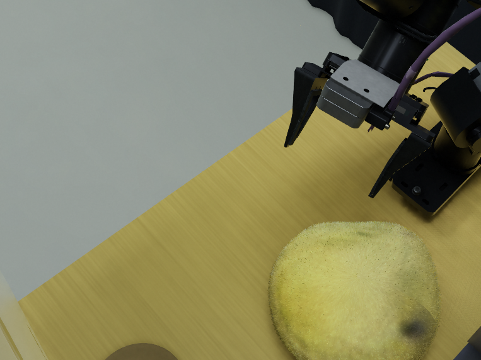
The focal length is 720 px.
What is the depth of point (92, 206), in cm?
172.0
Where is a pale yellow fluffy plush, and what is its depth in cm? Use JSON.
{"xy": [370, 329], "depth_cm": 73.4}
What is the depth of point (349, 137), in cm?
100.3
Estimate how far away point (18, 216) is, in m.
1.69
